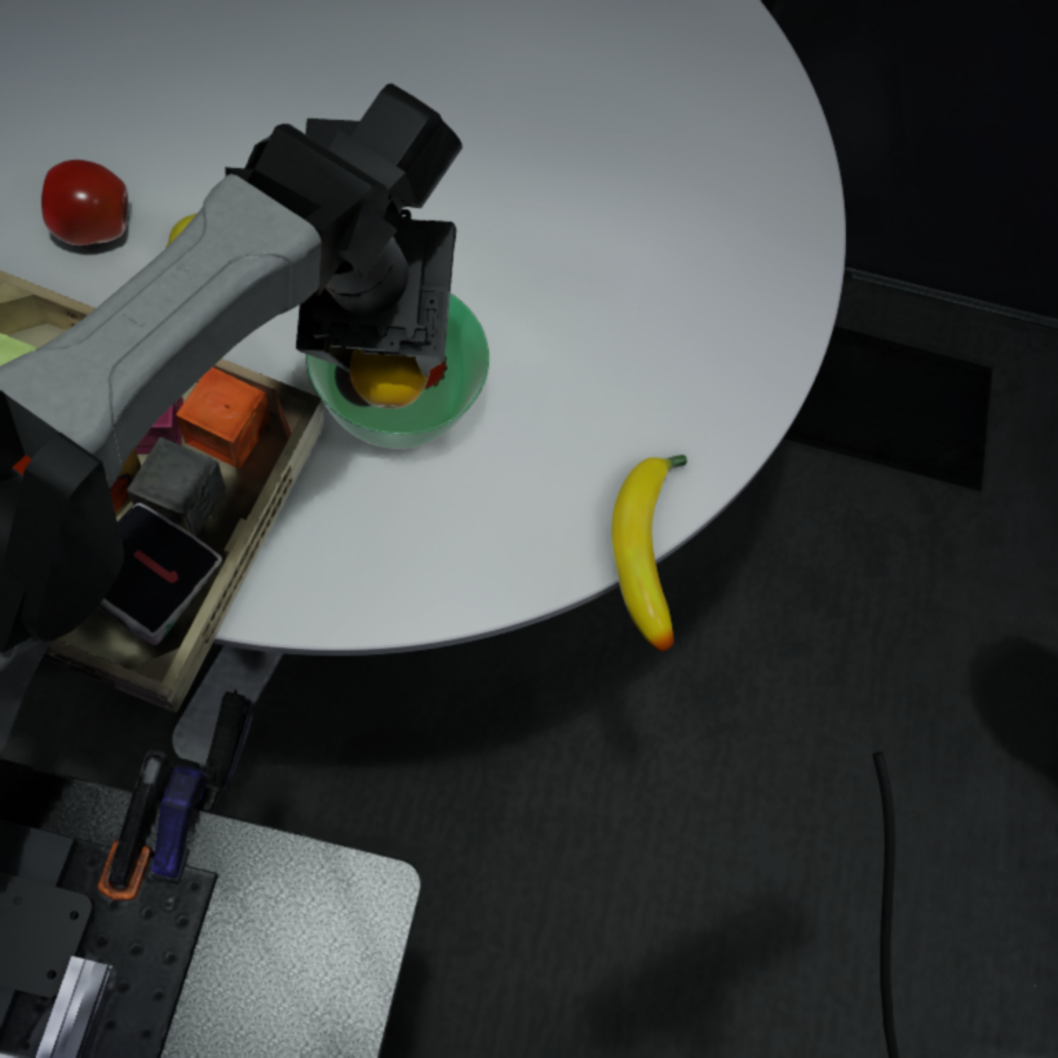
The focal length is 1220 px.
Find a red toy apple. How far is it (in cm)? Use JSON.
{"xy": [73, 188], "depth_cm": 106.3}
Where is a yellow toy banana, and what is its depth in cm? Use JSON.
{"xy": [639, 583], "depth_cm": 103.0}
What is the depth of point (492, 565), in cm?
105.5
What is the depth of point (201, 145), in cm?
118.3
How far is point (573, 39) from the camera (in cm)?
128.9
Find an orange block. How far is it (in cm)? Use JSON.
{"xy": [211, 420], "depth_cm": 101.4}
